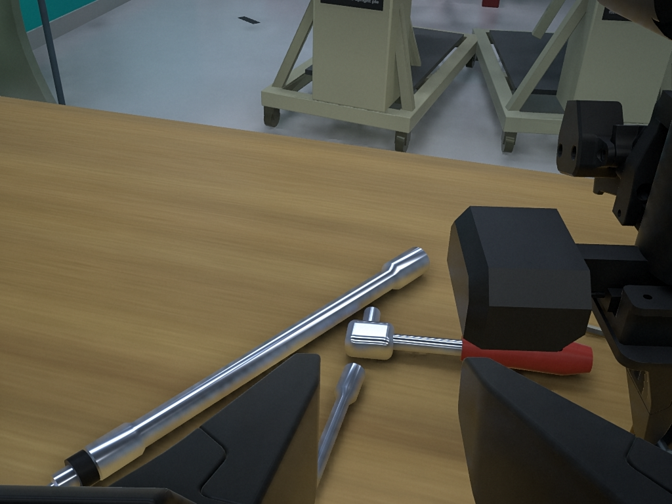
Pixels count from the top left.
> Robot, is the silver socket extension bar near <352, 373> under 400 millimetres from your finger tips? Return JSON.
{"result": true}
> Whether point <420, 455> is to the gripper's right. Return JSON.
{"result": true}
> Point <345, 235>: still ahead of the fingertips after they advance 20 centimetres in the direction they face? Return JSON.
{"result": true}
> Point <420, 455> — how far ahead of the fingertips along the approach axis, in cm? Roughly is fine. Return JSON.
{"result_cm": 21}
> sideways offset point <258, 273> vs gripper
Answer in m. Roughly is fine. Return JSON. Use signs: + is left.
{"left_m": 0.06}
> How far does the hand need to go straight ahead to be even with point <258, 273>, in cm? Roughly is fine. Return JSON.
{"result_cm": 37}
